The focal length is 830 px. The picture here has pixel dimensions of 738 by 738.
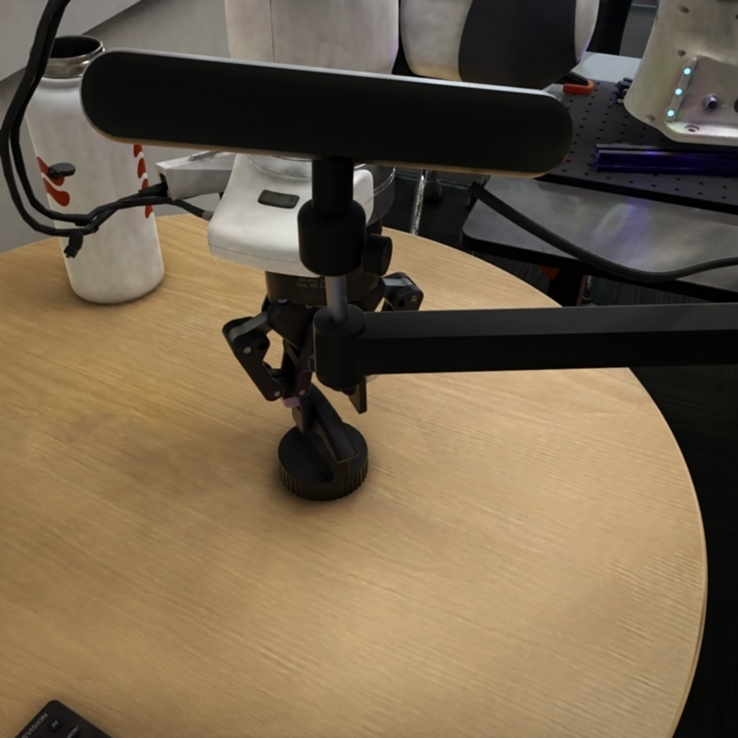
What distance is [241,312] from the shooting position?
789 millimetres

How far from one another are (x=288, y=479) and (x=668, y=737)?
11.75 inches

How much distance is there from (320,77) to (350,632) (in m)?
0.364

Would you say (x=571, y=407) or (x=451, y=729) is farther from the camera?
(x=571, y=407)

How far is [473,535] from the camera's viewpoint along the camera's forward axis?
588 millimetres

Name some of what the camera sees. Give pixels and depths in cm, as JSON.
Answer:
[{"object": "black desk", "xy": [556, 214], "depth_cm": 91.3}, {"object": "black bottle lid", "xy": [320, 478], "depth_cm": 60.2}]

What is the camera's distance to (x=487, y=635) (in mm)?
528

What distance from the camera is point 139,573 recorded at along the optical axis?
1.842 feet

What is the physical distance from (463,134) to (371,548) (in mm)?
355

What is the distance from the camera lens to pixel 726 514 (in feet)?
4.894

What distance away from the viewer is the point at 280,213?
428 millimetres

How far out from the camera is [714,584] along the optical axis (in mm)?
1379

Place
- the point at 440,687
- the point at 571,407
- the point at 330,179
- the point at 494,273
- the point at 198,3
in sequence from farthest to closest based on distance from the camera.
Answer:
the point at 198,3
the point at 494,273
the point at 571,407
the point at 440,687
the point at 330,179

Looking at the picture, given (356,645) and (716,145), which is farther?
(716,145)

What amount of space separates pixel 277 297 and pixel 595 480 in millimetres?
288

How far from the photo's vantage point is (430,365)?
1.188ft

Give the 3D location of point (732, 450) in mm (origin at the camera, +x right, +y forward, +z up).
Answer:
(709, 1614, -158)

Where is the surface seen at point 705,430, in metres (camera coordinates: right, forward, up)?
(0.672, 1.655, -0.123)
